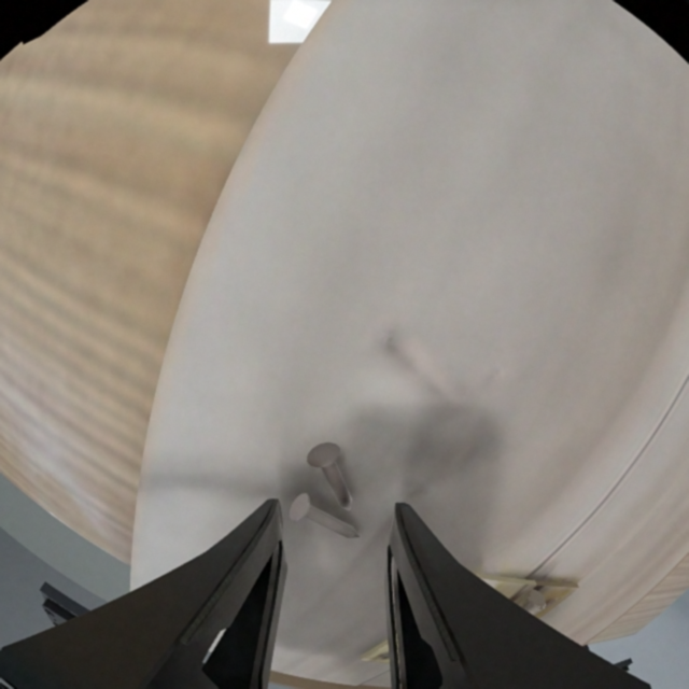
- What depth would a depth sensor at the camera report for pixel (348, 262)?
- around 78 millimetres
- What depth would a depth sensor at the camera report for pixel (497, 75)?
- around 62 millimetres
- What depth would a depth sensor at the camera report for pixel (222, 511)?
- around 104 millimetres
